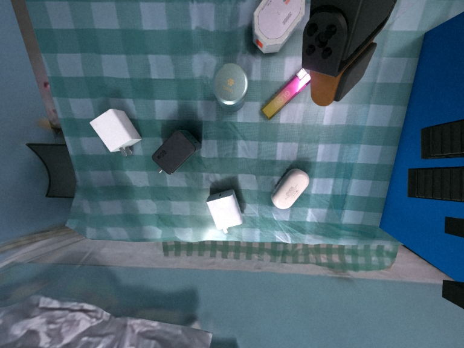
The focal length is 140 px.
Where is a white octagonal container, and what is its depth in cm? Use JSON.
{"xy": [271, 36], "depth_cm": 18.0}
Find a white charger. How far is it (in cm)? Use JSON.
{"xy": [222, 204], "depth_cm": 24.2}
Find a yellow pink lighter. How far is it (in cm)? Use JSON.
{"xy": [269, 112], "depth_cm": 21.7}
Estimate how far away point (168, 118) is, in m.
0.23
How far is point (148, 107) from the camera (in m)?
0.23
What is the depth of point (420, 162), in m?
0.20
